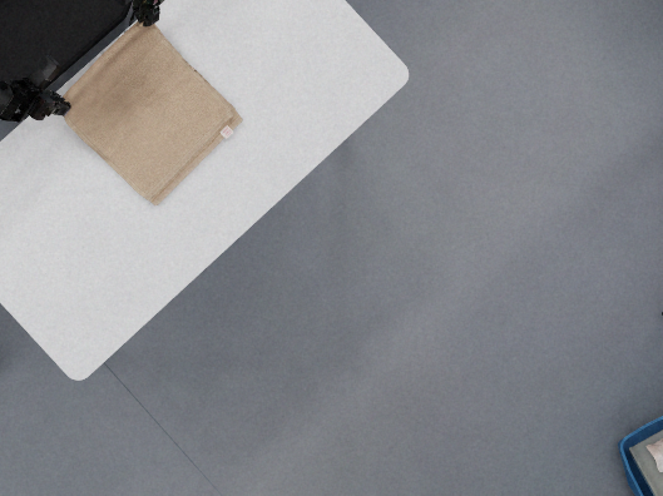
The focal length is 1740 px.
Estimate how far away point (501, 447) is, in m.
5.317
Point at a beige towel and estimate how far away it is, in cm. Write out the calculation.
Location: (138, 107)
Endpoints: (97, 60), (197, 165)
Span in pixels = sqrt((197 - 97)^2 + (165 - 60)^2) = 145 px
Actual span: about 38.0 cm
Distance = focal length * actual span / span in pixels = 1740 * 38.0 / 145 = 456.0 cm
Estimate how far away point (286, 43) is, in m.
4.567
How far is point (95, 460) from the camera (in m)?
5.199
